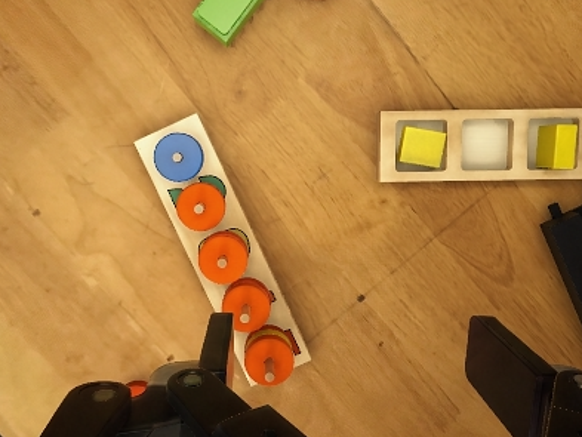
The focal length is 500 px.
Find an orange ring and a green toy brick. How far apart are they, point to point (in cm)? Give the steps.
Orange ring: pixel (187, 197), depth ≈ 36.9 cm
Green toy brick: pixel (225, 15), depth ≈ 35.4 cm
Offset in the image plane ≈ 13.3 cm
Depth offset = 36.9 - 35.4 = 1.5 cm
Distance = sqrt(offset in the image plane^2 + depth offset^2) = sqrt(13.3^2 + 1.5^2) = 13.4 cm
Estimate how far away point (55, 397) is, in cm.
40.7
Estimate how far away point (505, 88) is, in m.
0.387
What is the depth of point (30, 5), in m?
0.375
